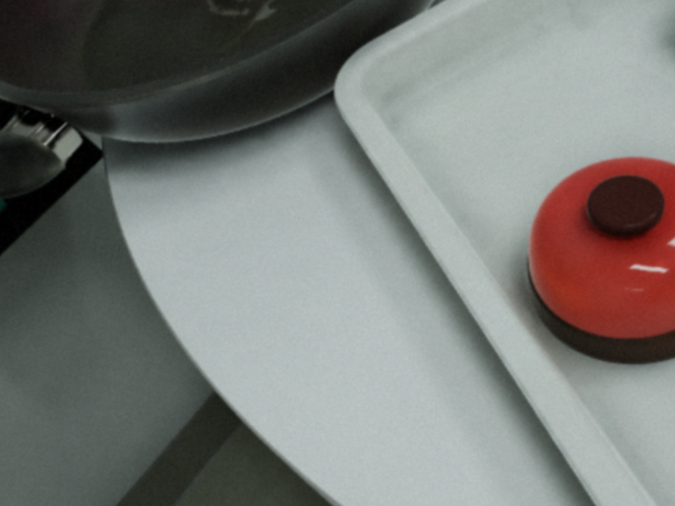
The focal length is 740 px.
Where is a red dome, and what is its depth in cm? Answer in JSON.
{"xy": [618, 258], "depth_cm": 22.0}
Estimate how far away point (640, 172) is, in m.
0.237
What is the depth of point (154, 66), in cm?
42.0
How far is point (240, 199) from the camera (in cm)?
34.4
